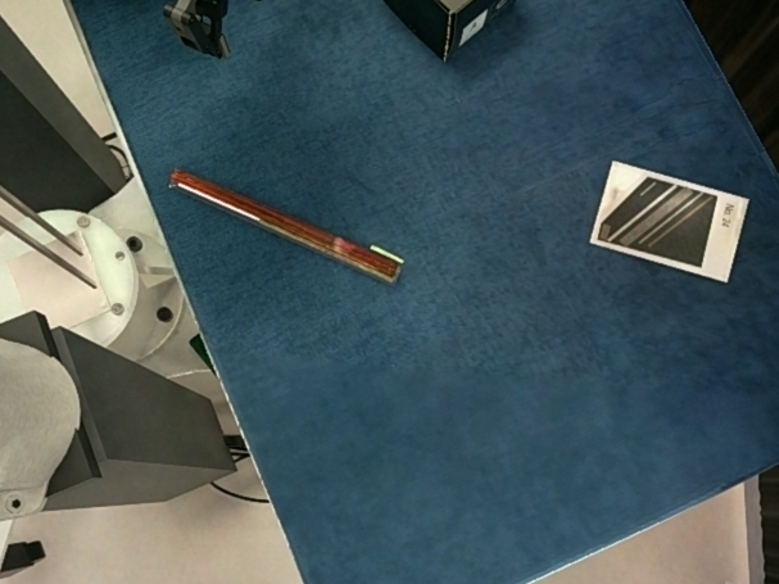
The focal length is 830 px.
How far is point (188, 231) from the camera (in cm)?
82.6
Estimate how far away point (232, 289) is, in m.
0.815
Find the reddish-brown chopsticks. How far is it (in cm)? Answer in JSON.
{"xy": [284, 226], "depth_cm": 81.9}
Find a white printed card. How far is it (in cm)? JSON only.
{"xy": [660, 235], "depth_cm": 82.2}
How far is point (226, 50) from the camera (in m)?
0.784
